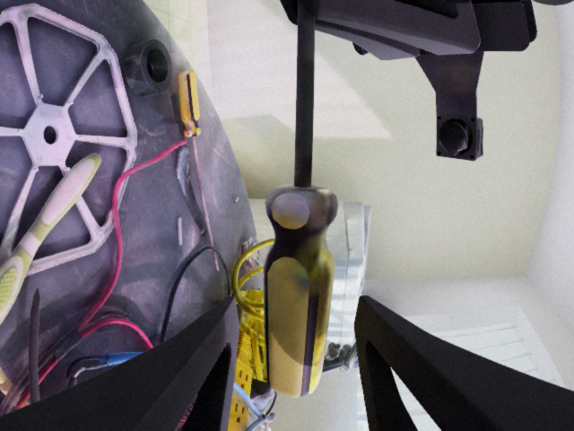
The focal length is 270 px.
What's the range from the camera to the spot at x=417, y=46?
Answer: 7.7 centimetres
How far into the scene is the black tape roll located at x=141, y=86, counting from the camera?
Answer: 16.2 centimetres
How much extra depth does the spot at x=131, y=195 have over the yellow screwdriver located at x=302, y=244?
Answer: 11.8 centimetres
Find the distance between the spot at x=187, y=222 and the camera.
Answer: 26.2 centimetres
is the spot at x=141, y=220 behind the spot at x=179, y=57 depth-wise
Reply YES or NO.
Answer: NO
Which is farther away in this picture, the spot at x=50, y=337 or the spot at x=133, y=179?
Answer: the spot at x=133, y=179
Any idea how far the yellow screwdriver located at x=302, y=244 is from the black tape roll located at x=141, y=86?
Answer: 18.0 centimetres
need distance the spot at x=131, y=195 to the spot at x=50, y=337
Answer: 11.4 centimetres
